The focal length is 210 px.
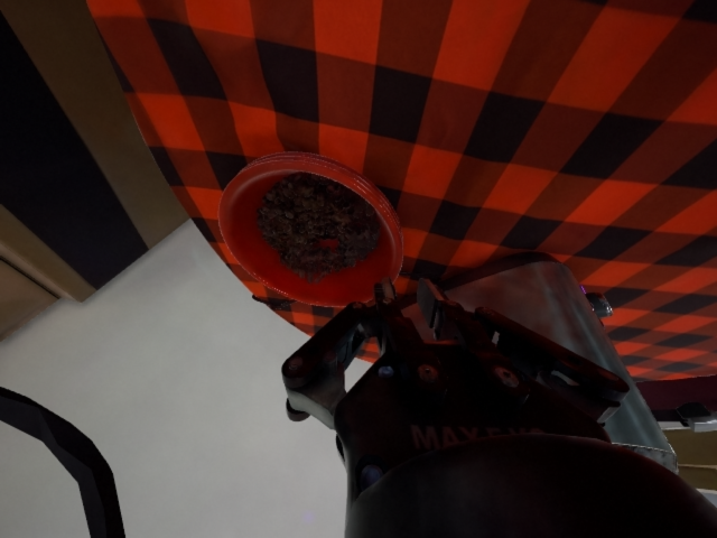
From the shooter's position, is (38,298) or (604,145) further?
(38,298)

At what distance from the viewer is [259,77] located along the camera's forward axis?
15.0 centimetres

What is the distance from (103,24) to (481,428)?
313mm

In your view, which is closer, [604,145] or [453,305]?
[453,305]

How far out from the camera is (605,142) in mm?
153

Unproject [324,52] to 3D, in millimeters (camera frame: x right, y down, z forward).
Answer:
(-23, -145, 138)

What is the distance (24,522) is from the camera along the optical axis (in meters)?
0.304

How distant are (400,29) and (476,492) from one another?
0.674ft

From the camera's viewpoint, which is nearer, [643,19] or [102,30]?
[643,19]

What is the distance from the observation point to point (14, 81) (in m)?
0.299

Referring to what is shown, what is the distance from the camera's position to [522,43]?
124 millimetres

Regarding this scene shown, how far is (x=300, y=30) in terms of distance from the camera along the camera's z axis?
0.133m

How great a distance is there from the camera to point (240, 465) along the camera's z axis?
40.7 cm

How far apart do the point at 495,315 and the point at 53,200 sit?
0.701 meters

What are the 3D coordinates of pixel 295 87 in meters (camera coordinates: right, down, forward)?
(-0.046, -0.132, 0.151)

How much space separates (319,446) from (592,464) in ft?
1.902

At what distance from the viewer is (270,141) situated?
0.182 m
